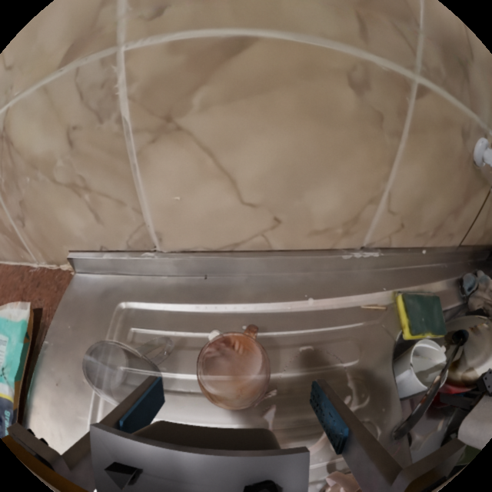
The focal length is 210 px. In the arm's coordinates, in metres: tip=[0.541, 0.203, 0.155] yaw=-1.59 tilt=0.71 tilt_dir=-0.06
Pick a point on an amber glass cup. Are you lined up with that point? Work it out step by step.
Amber glass cup: pixel (224, 364)
Spot straight below the gripper: (236, 410)
Offset right in the image ~ -0.011 m
Offset up in the image ~ 0.039 m
Image right, in the arm's axes = (cos(yaw), sin(yaw)) = (cos(-1.59), sin(-1.59)) = (-0.019, -1.000)
Image up, in the arm's axes = (-sin(yaw), cos(yaw)) = (1.000, -0.019)
Move = offset right * image right + offset up * image up = -0.011 * (-0.019, -1.000) + 0.039 * (1.000, -0.019) = (0.039, 0.010) m
New position = tip + move = (0.541, 0.203) + (0.039, 0.010) = (0.580, 0.213) m
Length of the move = sqrt(0.039**2 + 0.010**2) = 0.040 m
Lined up (within 0.02 m)? 0.040 >= 0.02, so no
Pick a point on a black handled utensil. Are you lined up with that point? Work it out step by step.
Black handled utensil: pixel (420, 407)
Spot straight below the gripper: (236, 410)
Offset right in the image ~ 0.250 m
Offset up in the image ~ -0.046 m
Image right, in the arm's axes = (cos(yaw), sin(yaw)) = (cos(-1.59), sin(-1.59)) = (-0.019, -1.000)
Image up, in the arm's axes = (-sin(yaw), cos(yaw)) = (1.000, -0.019)
Move = offset right * image right + offset up * image up = 0.250 * (-0.019, -1.000) + (-0.046) * (1.000, -0.019) = (-0.051, -0.249) m
New position = tip + move = (0.541, 0.203) + (-0.051, -0.249) = (0.490, -0.046) m
Length of the move = sqrt((-0.051)**2 + (-0.249)**2) = 0.254 m
Lined up (within 0.02 m)? 0.254 >= 0.02, so no
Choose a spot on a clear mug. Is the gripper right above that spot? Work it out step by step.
Clear mug: pixel (121, 373)
Spot straight below the gripper: (236, 410)
Offset right in the image ~ -0.108 m
Offset up in the image ~ 0.014 m
Image right, in the arm's axes = (cos(yaw), sin(yaw)) = (cos(-1.59), sin(-1.59)) = (-0.019, -1.000)
Image up, in the arm's axes = (-sin(yaw), cos(yaw)) = (1.000, -0.019)
Move = offset right * image right + offset up * image up = -0.108 * (-0.019, -1.000) + 0.014 * (1.000, -0.019) = (0.016, 0.108) m
New position = tip + move = (0.541, 0.203) + (0.016, 0.108) = (0.557, 0.311) m
Length of the move = sqrt(0.016**2 + 0.108**2) = 0.109 m
Lined up (within 0.02 m)? 0.109 >= 0.02, so no
